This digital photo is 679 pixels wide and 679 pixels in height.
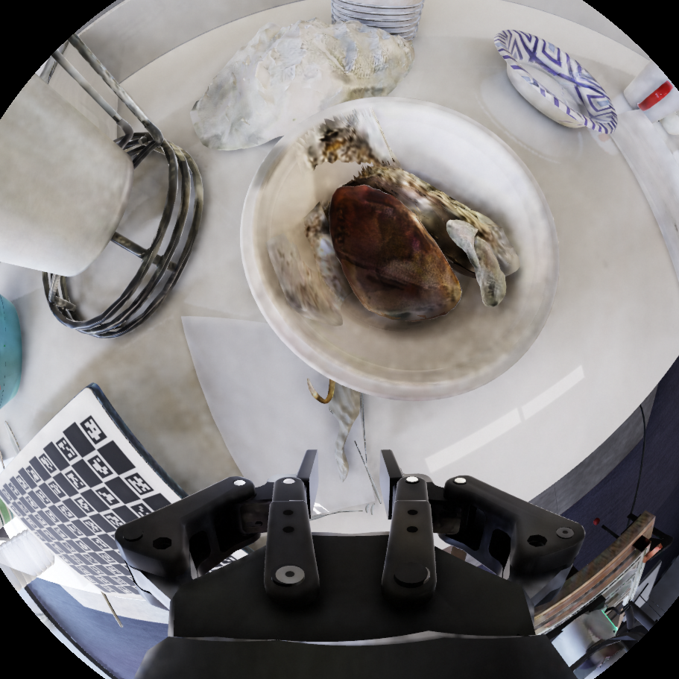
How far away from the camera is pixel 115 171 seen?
4.41 inches

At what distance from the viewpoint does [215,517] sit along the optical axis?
0.283 feet

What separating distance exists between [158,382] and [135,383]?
24 mm

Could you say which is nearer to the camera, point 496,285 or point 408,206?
point 496,285

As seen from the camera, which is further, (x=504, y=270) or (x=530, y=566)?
(x=504, y=270)

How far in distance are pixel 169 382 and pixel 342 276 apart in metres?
0.14

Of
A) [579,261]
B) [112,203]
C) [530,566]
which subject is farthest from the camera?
[579,261]

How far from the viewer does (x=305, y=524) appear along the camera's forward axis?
66 millimetres

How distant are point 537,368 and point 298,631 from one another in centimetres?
19.9

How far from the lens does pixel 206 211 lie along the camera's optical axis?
0.17 metres

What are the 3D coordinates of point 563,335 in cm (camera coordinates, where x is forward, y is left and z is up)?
(16.4, -16.3, 0.4)

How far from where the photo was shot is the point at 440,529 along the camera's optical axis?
8.9cm

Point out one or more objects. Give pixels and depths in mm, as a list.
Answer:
- blue patterned paper bowl (522,73): 128 mm

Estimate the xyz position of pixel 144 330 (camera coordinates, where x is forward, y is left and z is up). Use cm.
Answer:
(17.2, 14.0, 0.7)

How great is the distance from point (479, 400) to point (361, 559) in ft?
0.45

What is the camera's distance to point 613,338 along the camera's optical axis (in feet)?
0.53

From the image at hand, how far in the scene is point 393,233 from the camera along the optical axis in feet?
0.46

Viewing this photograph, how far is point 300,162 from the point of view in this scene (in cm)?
12.4
